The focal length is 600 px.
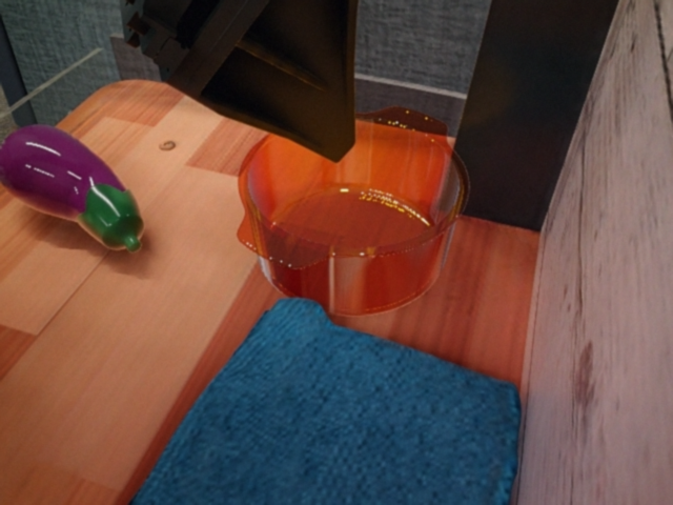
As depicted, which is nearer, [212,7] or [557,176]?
[212,7]

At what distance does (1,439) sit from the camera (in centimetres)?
18.5

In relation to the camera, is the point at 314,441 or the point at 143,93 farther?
the point at 143,93

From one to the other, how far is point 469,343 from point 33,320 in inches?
6.25

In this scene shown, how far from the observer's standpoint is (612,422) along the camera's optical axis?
0.092 m

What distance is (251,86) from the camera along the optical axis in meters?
0.207

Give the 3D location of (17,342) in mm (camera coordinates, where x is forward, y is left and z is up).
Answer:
(212, 113, -32)

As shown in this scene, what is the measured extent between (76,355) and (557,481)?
0.162 m

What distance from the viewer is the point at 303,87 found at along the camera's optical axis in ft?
0.704

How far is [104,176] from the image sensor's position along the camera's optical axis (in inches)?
9.48

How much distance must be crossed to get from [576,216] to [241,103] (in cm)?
11.5

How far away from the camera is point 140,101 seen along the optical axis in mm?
327

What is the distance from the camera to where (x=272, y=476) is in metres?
0.167

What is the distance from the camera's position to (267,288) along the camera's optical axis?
0.231 m

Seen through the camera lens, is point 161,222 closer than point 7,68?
Yes

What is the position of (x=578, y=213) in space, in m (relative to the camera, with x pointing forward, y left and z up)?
(0.164, -0.067, 0.011)
